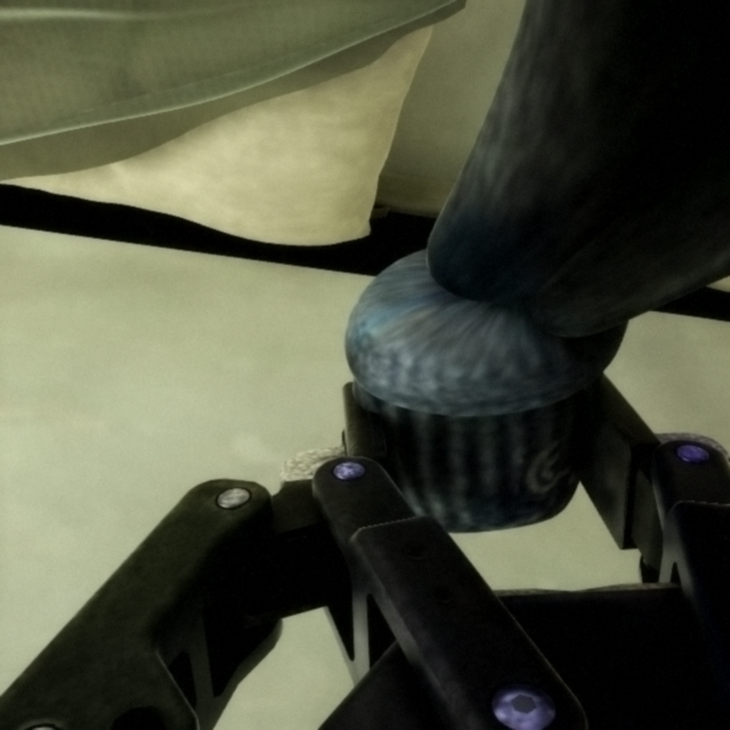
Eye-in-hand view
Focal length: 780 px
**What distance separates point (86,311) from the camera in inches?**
12.5

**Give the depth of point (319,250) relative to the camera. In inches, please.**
15.0

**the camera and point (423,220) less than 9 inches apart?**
No

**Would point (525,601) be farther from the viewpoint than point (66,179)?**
No

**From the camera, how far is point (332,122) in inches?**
11.5

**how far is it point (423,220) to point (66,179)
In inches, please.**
6.9

